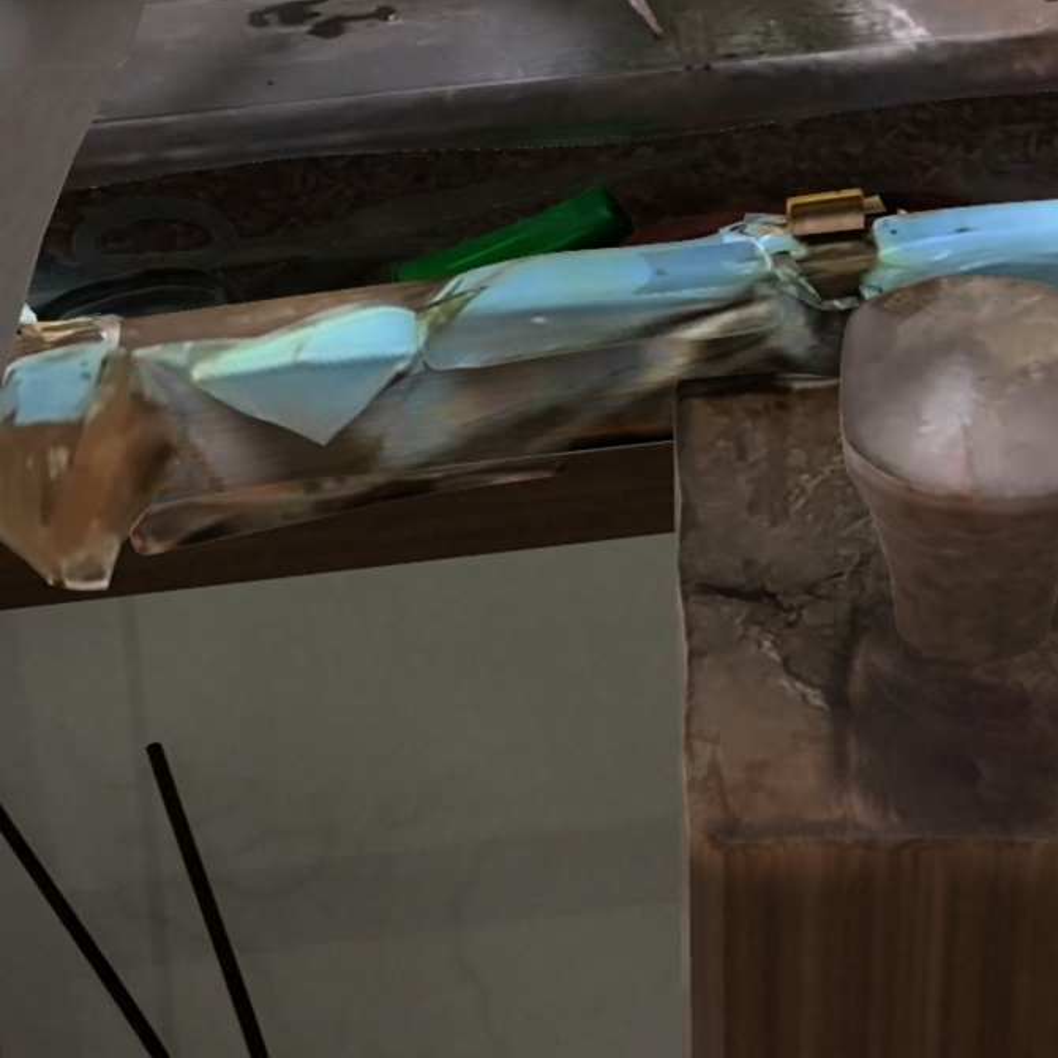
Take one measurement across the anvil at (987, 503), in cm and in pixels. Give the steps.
Real size ~ 10.1 cm
Opposite edges: (987, 274), (987, 661)
Size in the image = 661 - 274 = 387 px
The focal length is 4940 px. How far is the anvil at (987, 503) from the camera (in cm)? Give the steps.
Distance = focal length * real size / size in the image = 4940 * 10.1 / 387 = 128.9 cm
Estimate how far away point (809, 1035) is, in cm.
129.8
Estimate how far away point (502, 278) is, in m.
1.325
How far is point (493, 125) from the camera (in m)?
1.352
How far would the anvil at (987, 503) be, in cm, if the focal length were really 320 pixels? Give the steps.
Distance = focal length * real size / size in the image = 320 * 10.1 / 387 = 8.4 cm
